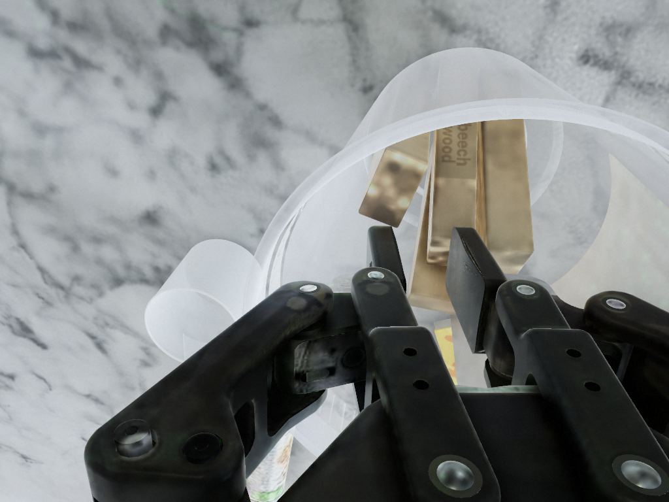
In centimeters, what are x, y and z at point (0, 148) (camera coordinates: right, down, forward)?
(-17.0, -5.2, 27.9)

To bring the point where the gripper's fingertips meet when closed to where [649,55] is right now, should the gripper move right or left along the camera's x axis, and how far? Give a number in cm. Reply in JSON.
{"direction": "right", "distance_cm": 9.8}

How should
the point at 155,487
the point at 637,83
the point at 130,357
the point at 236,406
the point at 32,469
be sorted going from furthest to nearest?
the point at 32,469 > the point at 130,357 > the point at 637,83 > the point at 236,406 > the point at 155,487

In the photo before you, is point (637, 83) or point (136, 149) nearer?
point (637, 83)

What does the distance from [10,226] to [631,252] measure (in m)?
0.303

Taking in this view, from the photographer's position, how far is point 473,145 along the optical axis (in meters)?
0.193

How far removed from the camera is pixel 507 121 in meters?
0.198

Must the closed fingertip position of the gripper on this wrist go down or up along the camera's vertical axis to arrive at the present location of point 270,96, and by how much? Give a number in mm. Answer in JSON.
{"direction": "up", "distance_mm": 70}

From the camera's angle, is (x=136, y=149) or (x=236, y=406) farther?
(x=136, y=149)

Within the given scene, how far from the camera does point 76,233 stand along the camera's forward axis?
0.299 meters

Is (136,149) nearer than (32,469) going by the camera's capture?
Yes

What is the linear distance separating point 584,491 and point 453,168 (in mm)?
129

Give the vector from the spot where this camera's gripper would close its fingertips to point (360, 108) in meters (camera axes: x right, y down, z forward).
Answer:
(-0.014, -0.064, 0.070)

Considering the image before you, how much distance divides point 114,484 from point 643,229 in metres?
0.155

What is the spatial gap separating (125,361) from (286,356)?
0.848 ft

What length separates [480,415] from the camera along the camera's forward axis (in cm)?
9.3

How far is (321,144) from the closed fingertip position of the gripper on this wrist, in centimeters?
10.1

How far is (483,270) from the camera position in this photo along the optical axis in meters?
0.139

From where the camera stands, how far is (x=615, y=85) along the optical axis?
222mm

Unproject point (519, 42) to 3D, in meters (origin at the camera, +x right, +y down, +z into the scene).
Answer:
(0.074, -0.083, 0.219)

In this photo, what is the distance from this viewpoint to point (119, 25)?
0.783ft

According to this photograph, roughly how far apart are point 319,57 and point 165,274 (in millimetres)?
148

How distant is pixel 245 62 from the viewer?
0.239 meters

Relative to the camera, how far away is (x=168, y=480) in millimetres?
77

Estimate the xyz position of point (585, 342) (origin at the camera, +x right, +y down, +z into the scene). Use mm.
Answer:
(46, 17, 101)

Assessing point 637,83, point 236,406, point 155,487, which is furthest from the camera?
point 637,83

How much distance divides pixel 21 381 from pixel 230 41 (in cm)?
27.8
